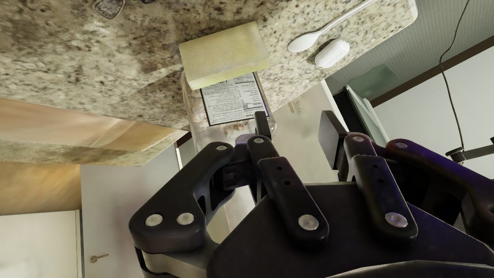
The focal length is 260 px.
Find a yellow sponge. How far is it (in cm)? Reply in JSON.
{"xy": [235, 53], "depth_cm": 35.3}
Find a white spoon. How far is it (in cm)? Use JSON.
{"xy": [313, 36], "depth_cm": 42.2}
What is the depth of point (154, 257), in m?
0.082
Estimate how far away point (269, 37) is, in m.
0.409
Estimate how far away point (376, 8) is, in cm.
41.8
